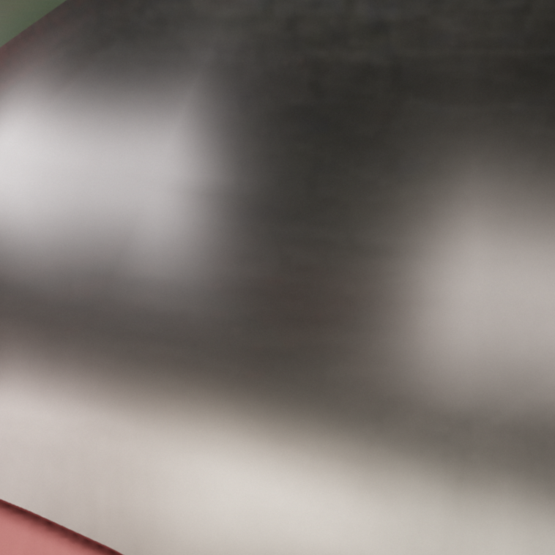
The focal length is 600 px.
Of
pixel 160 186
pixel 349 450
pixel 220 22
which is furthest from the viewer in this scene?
pixel 220 22

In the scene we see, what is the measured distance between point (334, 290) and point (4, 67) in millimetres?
103

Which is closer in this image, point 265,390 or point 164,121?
point 265,390

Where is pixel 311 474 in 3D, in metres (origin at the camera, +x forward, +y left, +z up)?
(0.077, -0.004, -0.025)

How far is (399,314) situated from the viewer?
9.2 centimetres

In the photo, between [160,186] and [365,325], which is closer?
[365,325]

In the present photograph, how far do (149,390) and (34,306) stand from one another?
1.02 inches

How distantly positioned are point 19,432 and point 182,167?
0.06 metres

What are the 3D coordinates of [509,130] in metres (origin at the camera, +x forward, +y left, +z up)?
(0.119, -0.046, 0.029)

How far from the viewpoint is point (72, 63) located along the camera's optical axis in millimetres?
141

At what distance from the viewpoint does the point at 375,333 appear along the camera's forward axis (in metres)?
0.09

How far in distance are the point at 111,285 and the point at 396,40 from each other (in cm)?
9.1

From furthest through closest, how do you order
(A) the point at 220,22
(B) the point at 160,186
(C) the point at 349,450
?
1. (A) the point at 220,22
2. (B) the point at 160,186
3. (C) the point at 349,450

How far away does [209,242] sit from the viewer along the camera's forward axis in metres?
0.10

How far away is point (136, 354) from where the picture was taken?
0.293 feet

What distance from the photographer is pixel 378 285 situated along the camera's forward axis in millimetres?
96

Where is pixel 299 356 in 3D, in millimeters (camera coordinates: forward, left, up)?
(88, -3, -12)

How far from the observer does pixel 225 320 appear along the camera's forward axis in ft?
0.30

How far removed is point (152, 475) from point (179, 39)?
4.27 inches

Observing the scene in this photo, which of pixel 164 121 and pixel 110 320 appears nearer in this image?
pixel 110 320

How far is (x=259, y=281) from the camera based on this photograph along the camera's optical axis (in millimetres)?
97

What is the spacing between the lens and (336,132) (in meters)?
0.12
